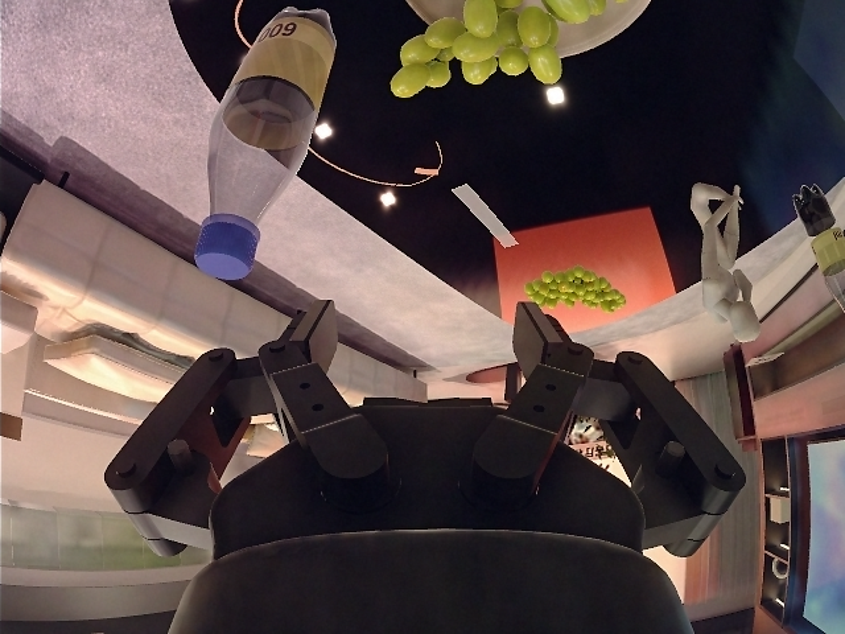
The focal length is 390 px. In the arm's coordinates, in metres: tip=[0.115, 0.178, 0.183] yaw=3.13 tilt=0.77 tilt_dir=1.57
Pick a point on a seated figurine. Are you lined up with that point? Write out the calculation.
Seated figurine: pixel (743, 326)
Spot straight below the gripper: (421, 61)
Gap right in the image ≈ 0.398 m
Gap up in the image ≈ -0.199 m
Image right, in the arm's axes = (cos(yaw), sin(yaw)) = (cos(3.13), sin(3.13)) = (-1.000, 0.012)
Image up, in the arm's axes = (-sin(yaw), cos(yaw)) = (-0.012, -1.000)
Move = gap right · image right + gap up · image up = 0.398 · (-1.000, 0.012) + (-0.199) · (-0.012, -1.000) = (-0.396, 0.204) m
New position = tip + move = (0.115, 0.178) + (-0.396, 0.204) = (-0.281, 0.382) m
Length of the move = √((-0.396)² + 0.204²) = 0.445 m
Lined up (within 0.02 m)? 0.445 ≥ 0.02, so no
